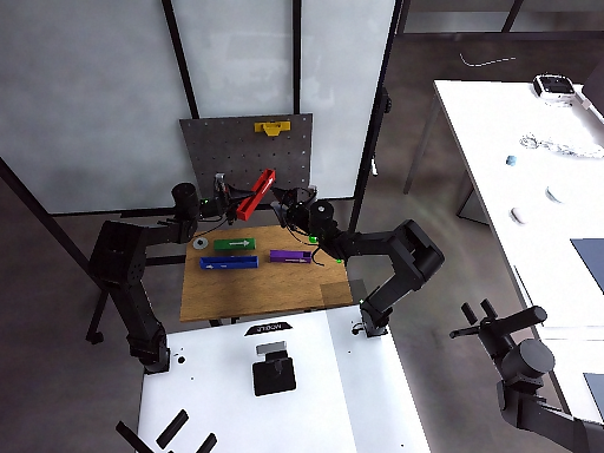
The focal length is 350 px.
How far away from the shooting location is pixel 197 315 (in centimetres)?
107.9

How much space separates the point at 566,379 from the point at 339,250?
0.694m

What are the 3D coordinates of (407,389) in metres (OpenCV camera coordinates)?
(0.279, 0.432, 0.927)

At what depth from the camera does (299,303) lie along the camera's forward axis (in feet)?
3.643

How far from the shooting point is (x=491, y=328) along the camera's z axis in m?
0.727

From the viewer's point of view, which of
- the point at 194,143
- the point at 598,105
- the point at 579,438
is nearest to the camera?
the point at 579,438

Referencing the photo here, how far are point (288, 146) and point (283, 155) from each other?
0.037 m

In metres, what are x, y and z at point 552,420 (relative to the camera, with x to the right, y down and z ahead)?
(0.379, 0.294, 0.531)

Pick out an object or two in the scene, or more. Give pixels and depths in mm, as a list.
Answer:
- green chute (244, 243): 1213 mm
- blue chute (232, 260): 1188 mm
- red chute (243, 208): 999 mm

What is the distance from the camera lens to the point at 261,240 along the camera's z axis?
1263mm

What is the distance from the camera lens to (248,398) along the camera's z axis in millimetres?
905

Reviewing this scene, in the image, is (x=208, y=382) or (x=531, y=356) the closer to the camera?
(x=531, y=356)

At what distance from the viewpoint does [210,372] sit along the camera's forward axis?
0.944 m

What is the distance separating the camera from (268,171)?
3.550ft

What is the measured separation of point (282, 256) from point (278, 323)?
0.237 m

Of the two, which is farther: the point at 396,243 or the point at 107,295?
the point at 107,295

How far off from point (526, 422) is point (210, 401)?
0.696 m

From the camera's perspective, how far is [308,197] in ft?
3.383
